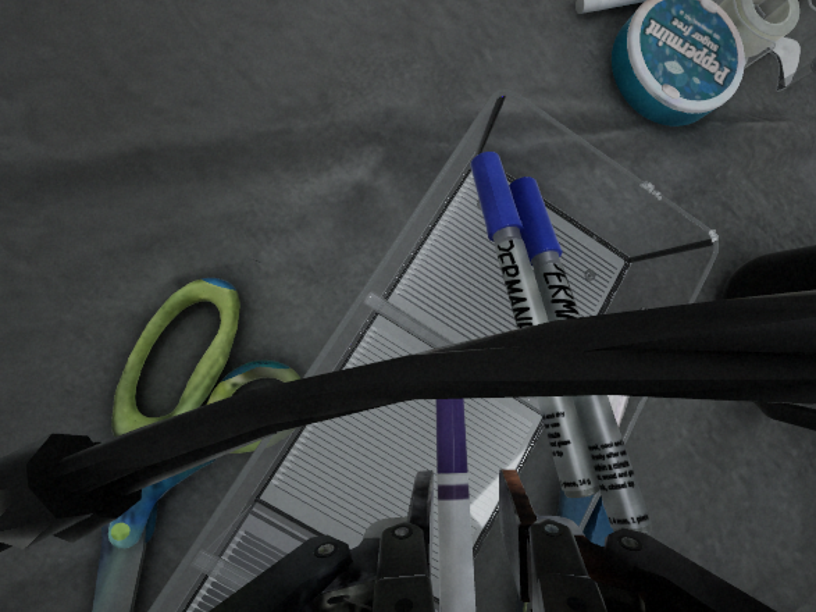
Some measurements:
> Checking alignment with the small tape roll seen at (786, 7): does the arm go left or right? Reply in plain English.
Relative to my fingers, the small tape roll seen at (786, 7) is on my right.
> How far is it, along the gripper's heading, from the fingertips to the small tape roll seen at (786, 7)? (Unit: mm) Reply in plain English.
Looking down the gripper's axis, the fingertips are behind the small tape roll seen at (786, 7) by 77mm.
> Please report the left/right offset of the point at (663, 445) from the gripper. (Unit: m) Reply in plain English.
Measured left/right from the fingertips, the point at (663, 445) sits 0.121m to the right.
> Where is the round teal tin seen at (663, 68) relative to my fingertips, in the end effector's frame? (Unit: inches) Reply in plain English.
The hand-frame displacement from the fingertips to the round teal tin seen at (663, 68) is 4.8in to the right, 8.4in up and 2.4in forward.
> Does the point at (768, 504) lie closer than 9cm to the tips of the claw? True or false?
False.
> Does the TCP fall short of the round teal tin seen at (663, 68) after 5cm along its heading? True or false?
True.
